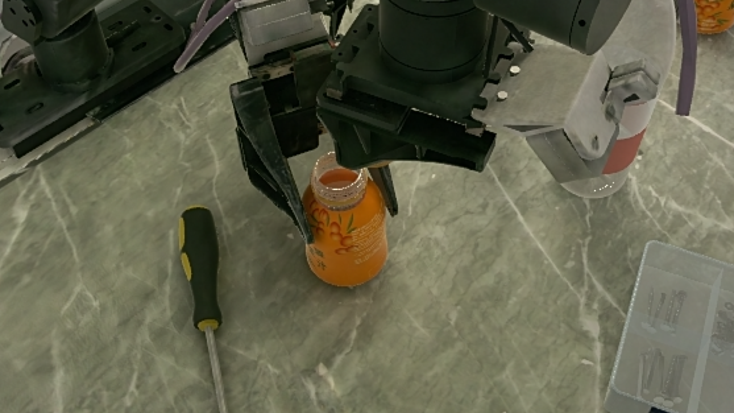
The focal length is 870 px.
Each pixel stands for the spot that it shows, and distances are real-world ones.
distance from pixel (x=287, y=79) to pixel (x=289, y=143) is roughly 52 mm
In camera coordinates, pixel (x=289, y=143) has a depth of 655 mm.
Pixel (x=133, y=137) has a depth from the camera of 774 mm.
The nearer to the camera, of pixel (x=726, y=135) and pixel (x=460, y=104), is pixel (x=460, y=104).
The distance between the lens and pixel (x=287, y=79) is 627 mm.
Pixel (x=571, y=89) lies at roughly 441 mm from the camera.
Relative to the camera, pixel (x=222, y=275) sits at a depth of 689 mm.
